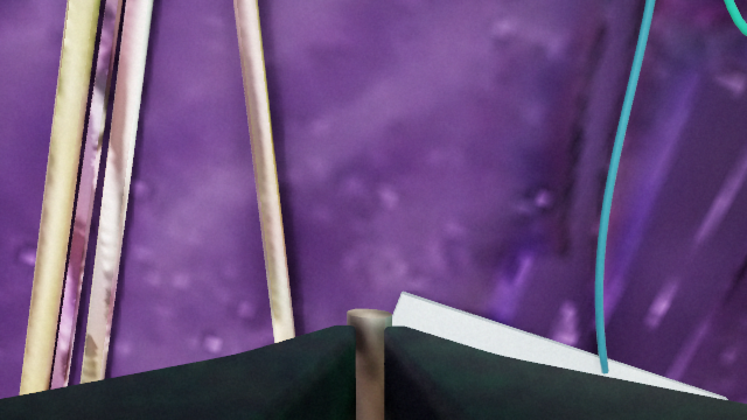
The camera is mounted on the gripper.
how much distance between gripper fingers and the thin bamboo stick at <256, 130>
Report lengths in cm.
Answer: 5.3 centimeters
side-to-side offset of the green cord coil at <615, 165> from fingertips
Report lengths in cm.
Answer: 4.1 centimeters to the right
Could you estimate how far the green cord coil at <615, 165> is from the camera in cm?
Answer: 12.5 centimeters
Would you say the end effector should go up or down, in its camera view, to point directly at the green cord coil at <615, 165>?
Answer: up
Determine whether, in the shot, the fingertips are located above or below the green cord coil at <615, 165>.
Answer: below
